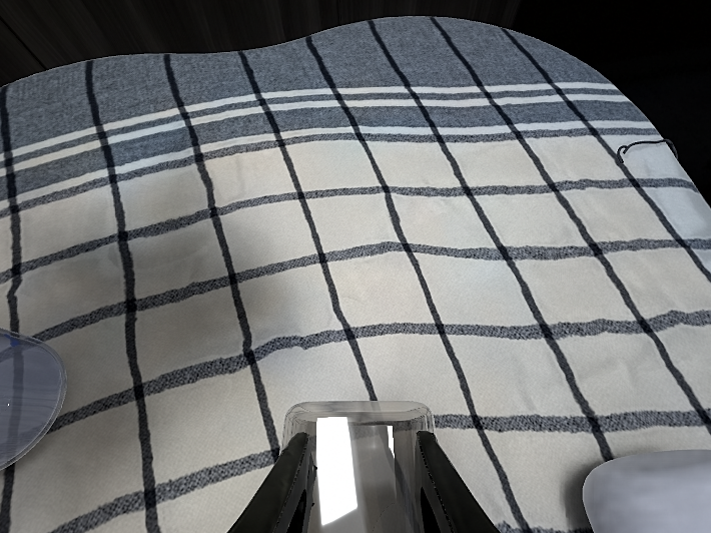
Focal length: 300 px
Tell me whether the spot at column 240, row 114 or the spot at column 141, row 524 is closer to the end effector's fingertips. -> The spot at column 141, row 524 is nearer.
Are my finger tips less than 40 centimetres off from the spot at column 29, row 249? Return a boolean. -> true
